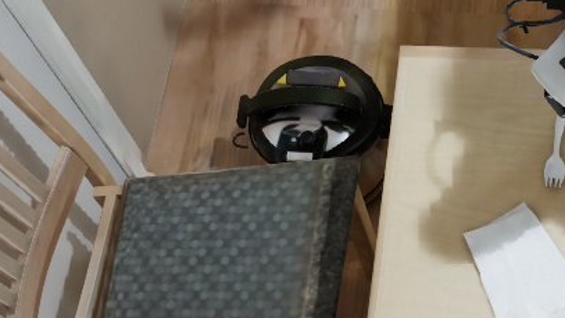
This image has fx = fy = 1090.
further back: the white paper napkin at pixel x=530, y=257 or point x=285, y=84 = Point x=285, y=84.
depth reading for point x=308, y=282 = 176 centimetres.
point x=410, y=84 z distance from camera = 157 centimetres.
